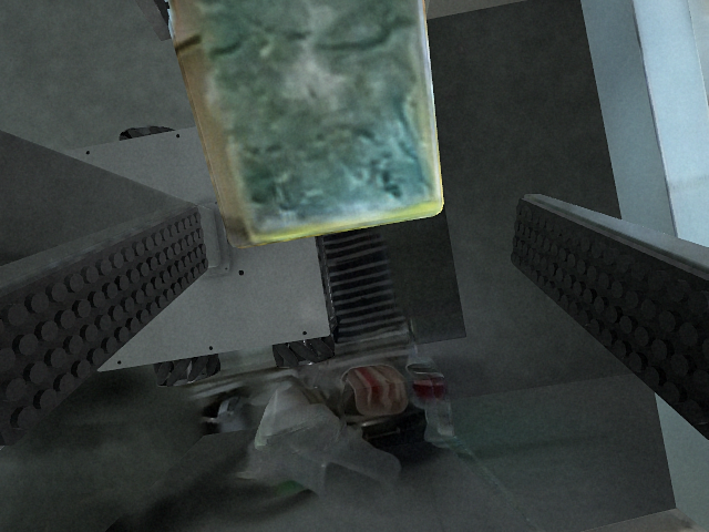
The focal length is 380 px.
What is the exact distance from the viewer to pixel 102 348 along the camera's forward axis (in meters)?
0.072

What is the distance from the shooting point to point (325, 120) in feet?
0.439

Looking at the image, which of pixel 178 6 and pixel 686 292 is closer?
pixel 686 292

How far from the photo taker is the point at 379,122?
0.134m

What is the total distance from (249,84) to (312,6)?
32 millimetres

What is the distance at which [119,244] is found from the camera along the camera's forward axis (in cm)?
7.8

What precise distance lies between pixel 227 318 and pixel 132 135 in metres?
0.604

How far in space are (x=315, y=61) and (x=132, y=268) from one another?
90 millimetres

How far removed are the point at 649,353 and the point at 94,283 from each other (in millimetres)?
96

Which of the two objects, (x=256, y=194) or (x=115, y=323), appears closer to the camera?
(x=115, y=323)

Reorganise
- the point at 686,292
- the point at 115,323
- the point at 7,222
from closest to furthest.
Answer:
the point at 686,292
the point at 115,323
the point at 7,222

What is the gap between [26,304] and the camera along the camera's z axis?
5.6 centimetres

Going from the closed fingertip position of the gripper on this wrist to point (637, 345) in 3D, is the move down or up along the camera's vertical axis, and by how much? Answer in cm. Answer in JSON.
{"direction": "down", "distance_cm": 2.8}

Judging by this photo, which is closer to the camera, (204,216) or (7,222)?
(7,222)

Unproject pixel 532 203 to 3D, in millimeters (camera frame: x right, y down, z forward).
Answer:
(48, -17, 103)

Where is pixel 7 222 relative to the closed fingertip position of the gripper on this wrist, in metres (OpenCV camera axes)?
(-0.349, -0.029, 0.252)

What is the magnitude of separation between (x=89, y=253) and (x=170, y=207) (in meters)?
0.040

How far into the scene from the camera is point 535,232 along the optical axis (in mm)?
99

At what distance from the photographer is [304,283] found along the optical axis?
914 mm

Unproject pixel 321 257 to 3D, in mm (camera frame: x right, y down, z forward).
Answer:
(-89, -23, 1048)

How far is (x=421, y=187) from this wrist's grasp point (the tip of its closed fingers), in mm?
29

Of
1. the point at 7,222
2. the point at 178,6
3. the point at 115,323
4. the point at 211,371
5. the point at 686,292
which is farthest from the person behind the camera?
the point at 211,371

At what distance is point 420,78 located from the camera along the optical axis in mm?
130

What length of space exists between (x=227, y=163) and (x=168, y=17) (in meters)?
0.048

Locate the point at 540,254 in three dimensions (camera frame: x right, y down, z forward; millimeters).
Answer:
(47, -3, 97)

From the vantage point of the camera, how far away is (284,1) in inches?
4.83

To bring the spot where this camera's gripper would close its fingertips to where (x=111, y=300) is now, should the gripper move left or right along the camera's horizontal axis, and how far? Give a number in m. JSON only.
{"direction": "left", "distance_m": 0.049}
